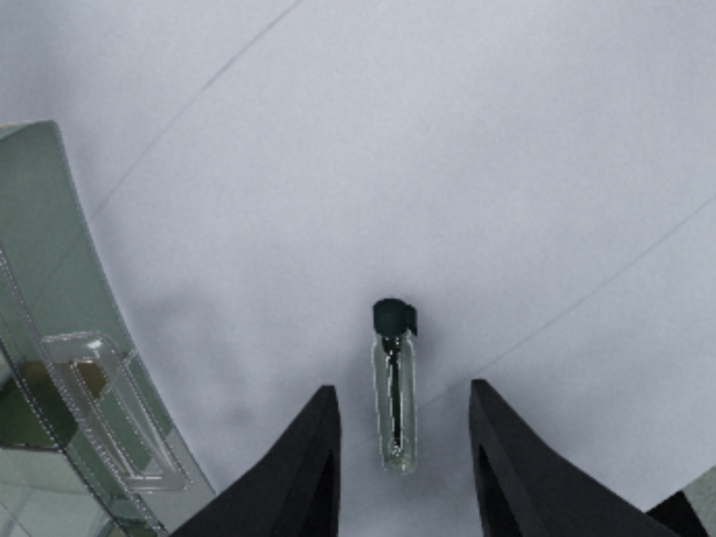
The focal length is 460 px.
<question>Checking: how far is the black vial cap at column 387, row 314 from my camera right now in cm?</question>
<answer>The depth of the black vial cap at column 387, row 314 is 10 cm.</answer>
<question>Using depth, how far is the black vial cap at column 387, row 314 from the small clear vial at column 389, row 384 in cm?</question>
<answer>The estimated distance from the small clear vial at column 389, row 384 to the black vial cap at column 387, row 314 is 2 cm.</answer>
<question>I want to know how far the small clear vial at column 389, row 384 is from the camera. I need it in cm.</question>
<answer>The distance from the camera to the small clear vial at column 389, row 384 is 10 cm.</answer>
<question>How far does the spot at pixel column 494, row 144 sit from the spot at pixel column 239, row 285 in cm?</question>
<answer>The distance of the spot at pixel column 239, row 285 from the spot at pixel column 494, row 144 is about 6 cm.</answer>
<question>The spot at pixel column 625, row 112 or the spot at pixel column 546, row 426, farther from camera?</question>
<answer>From the camera's viewpoint, the farther of the spot at pixel column 625, row 112 and the spot at pixel column 546, row 426 is the spot at pixel column 546, row 426.</answer>
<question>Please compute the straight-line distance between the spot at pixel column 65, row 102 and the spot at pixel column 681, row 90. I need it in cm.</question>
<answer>distance from the spot at pixel column 65, row 102 to the spot at pixel column 681, row 90 is roughly 14 cm</answer>
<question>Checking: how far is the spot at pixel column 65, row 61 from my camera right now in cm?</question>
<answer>In this image, the depth of the spot at pixel column 65, row 61 is roughly 9 cm.</answer>
